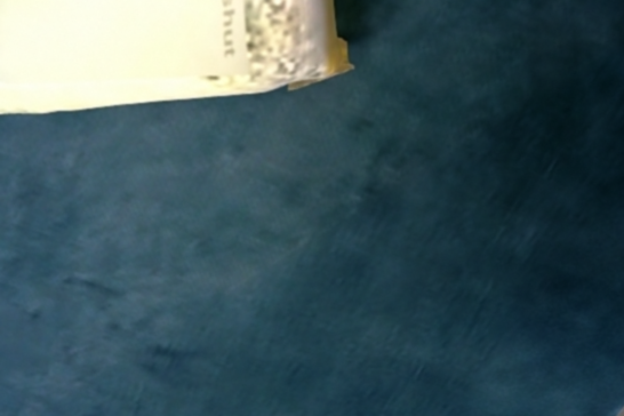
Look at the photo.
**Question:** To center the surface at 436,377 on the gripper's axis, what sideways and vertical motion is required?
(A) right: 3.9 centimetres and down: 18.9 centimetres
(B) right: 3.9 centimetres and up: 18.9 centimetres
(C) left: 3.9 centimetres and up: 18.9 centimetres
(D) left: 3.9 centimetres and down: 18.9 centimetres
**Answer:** A

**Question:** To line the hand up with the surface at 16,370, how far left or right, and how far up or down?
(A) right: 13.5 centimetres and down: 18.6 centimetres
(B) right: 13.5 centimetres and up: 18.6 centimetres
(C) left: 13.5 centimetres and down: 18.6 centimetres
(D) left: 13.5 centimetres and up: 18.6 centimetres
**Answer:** C

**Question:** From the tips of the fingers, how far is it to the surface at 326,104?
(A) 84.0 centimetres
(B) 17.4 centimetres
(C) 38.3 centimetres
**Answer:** B

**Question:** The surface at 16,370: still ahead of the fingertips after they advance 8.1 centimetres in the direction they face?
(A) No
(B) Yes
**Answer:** B

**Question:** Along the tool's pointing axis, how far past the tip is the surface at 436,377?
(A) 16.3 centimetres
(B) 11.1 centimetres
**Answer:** A

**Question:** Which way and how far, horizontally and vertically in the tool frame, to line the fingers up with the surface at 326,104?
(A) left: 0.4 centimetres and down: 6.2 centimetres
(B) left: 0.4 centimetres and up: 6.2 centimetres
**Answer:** A

